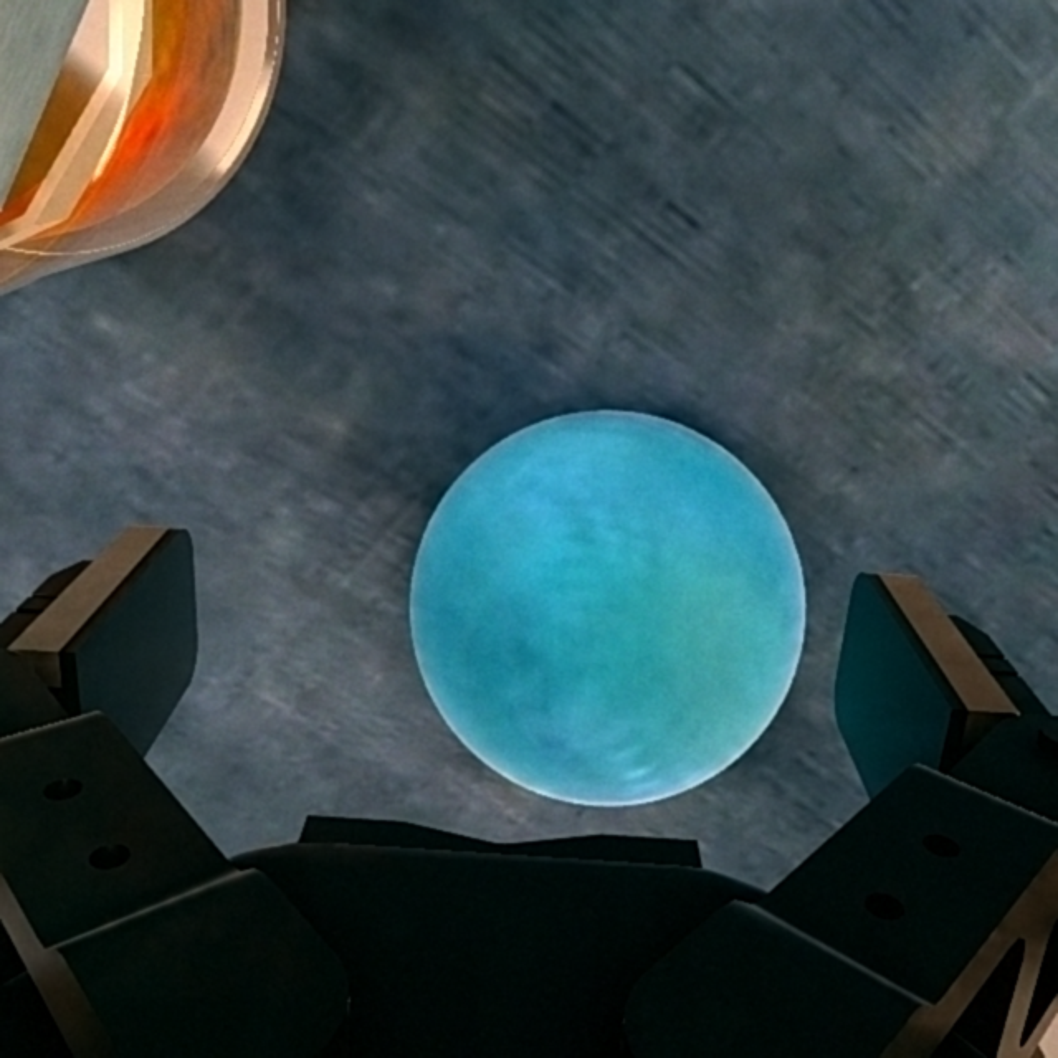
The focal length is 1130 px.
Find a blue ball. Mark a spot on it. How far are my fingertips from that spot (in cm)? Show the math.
Where the fingertips would meet: at (520, 598), depth ≈ 15.4 cm
Blue ball: at (538, 620), depth ≈ 14.9 cm
Ahead = object depth − fingertip depth = 14.9 − 15.4 = -0.5 cm
Right of the fingertips ≈ 0.2 cm
Down from the fingertips ≈ 0.3 cm
Straight-line distance = √(ahead² + right² + down²) = √((-0.5)² + 0.2² + 0.3²) = 0.6 cm
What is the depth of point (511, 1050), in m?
0.07
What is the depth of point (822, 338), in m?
0.19
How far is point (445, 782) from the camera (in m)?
0.22
